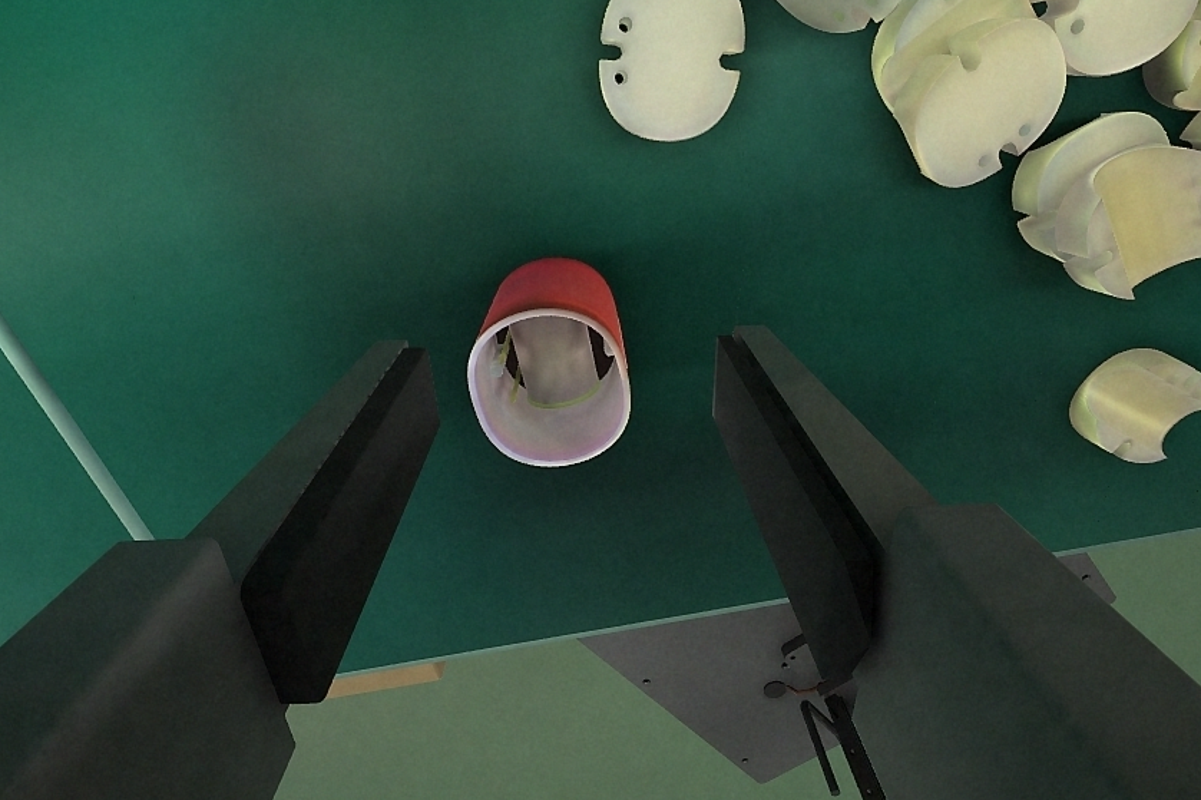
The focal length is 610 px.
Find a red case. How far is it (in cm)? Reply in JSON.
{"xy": [526, 373], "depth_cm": 12.4}
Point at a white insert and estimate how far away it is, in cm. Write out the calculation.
Location: (688, 2)
Edges: (602, 41), (720, 56)
Size in the image = √((720 − 602)² + (56 − 41)²) = 119 px
Actual size ≈ 2.1 cm
Distance from the camera = focal length × actual size / size in the image = 610 × 2.1 / 119 = 10.8 cm
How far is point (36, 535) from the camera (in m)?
0.159
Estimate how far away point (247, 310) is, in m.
0.134
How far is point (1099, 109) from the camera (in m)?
0.121
